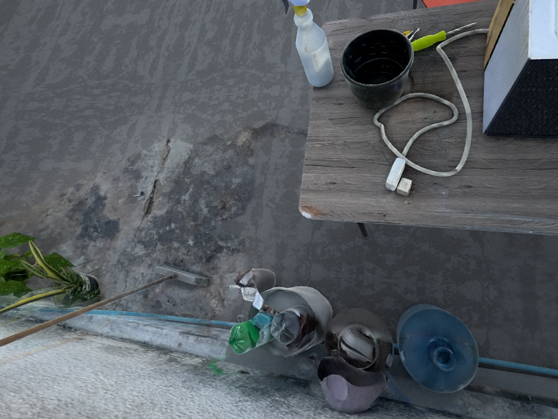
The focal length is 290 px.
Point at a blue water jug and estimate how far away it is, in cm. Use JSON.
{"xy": [423, 327], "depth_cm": 91.3}
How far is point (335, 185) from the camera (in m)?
0.74
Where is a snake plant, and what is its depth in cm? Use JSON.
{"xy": [65, 284], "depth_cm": 149.9}
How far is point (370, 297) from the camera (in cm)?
125.9
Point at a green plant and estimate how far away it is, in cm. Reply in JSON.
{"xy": [30, 272], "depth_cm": 144.2}
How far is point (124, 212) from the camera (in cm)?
174.9
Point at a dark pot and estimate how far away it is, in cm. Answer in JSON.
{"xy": [380, 80], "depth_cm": 78.4}
